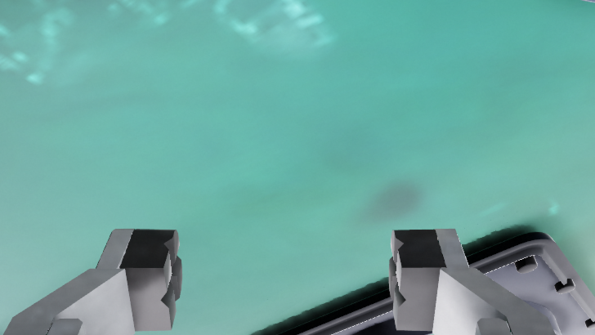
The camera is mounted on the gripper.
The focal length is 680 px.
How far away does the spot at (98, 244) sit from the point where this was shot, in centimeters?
About 35.8 centimeters
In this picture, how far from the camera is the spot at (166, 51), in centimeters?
About 25.6 centimeters
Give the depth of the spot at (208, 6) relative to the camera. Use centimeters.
About 24.2 centimeters
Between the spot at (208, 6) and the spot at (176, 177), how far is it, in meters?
About 0.104 meters
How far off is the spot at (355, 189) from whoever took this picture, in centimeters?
About 35.7 centimeters
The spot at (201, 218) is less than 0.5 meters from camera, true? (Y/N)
Y
